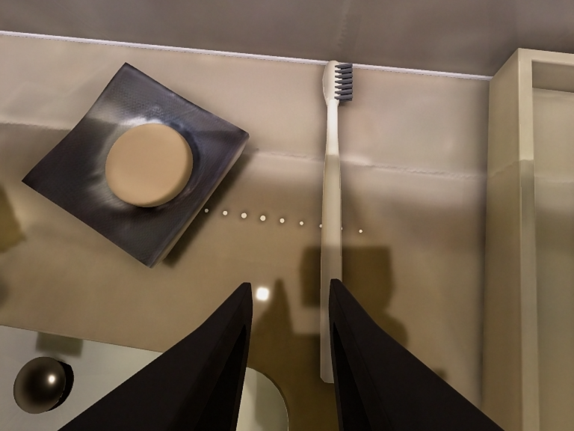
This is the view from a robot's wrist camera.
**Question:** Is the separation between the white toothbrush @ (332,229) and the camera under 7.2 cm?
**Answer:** no

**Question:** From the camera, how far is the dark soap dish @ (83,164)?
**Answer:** approximately 17.0 cm

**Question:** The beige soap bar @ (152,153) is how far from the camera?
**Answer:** approximately 16.3 cm

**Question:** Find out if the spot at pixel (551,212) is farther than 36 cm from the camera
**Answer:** no

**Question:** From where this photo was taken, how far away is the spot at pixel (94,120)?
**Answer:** approximately 17.3 cm

